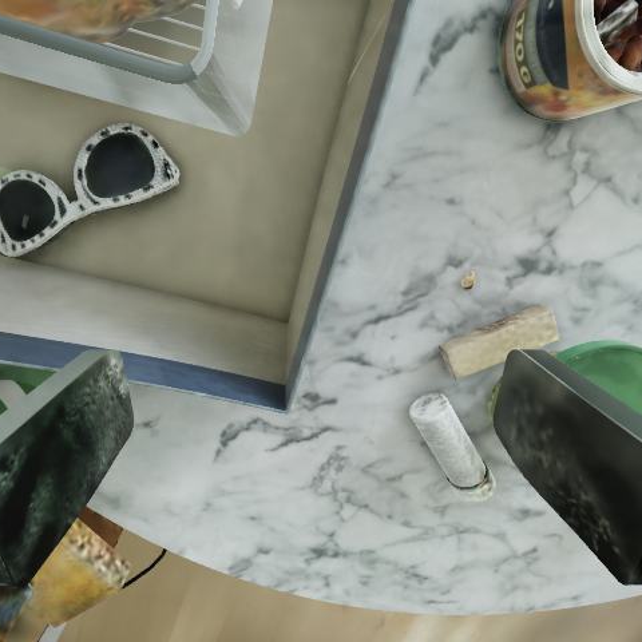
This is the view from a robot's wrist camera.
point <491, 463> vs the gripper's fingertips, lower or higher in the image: lower
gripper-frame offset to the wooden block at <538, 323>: right by 160 millimeters, down by 43 millimeters, forward by 141 millimeters
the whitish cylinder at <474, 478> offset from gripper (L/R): right by 128 millimeters
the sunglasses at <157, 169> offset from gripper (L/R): left by 87 millimeters
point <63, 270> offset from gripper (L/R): left by 162 millimeters
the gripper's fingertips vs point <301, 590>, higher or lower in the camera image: higher
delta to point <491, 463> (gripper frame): right by 159 millimeters, down by 174 millimeters, forward by 152 millimeters
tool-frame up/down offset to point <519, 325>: down by 45 millimeters
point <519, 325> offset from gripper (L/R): right by 148 millimeters
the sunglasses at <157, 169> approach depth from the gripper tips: 142 millimeters
